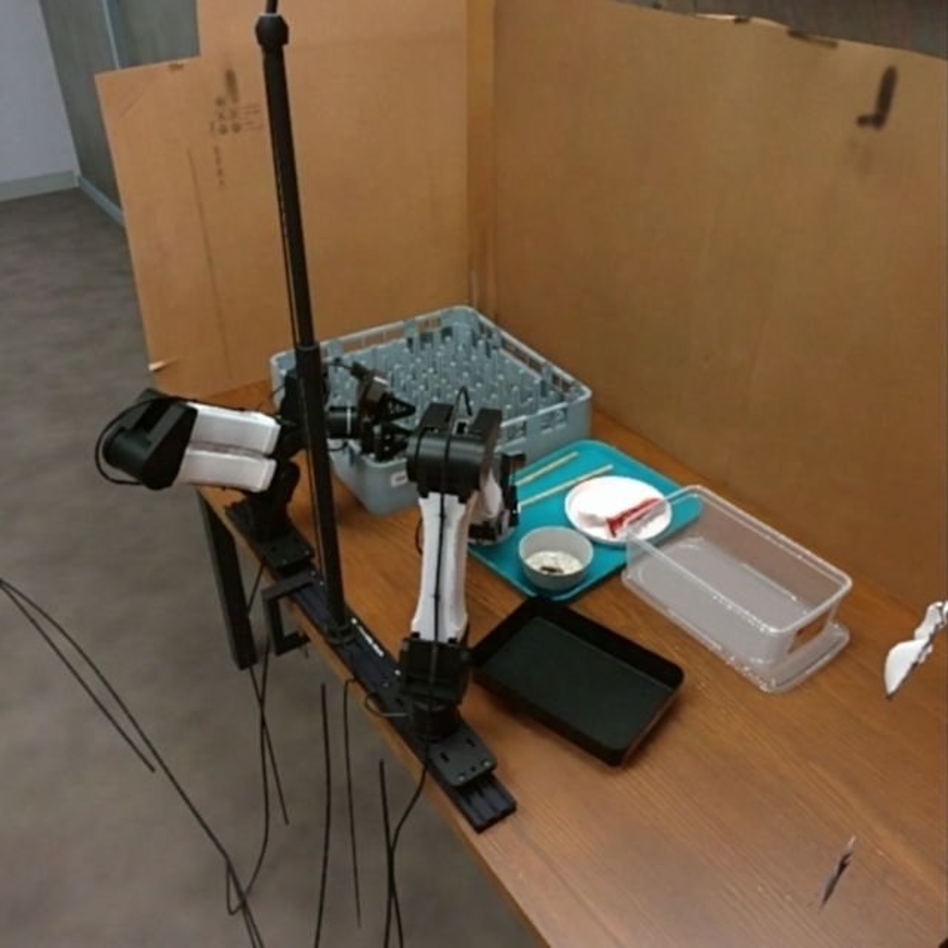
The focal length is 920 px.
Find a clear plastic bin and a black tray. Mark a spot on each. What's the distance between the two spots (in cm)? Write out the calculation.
Clear plastic bin: at (671, 545), depth ≈ 157.7 cm
Black tray: at (531, 671), depth ≈ 135.2 cm
Offset in the image plane ≈ 30.5 cm
Depth offset = 157.7 − 135.2 = 22.5 cm
Straight-line distance = √(offset in the image plane² + depth offset²) = √(30.5² + 22.5²) = 37.9 cm
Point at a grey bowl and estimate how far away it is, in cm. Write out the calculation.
Position in the image: (539, 544)
Edge pixels: (521, 558), (591, 558)
Size in pixels = 591 − 521 = 70 px
Actual size ≈ 11.5 cm
Distance = focal length × actual size / size in pixels = 920 × 11.5 / 70 = 151.1 cm
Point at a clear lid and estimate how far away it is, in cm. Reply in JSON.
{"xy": [808, 662], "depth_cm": 136.4}
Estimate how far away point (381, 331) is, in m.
2.05
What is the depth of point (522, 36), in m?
1.80
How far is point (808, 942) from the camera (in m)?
1.03
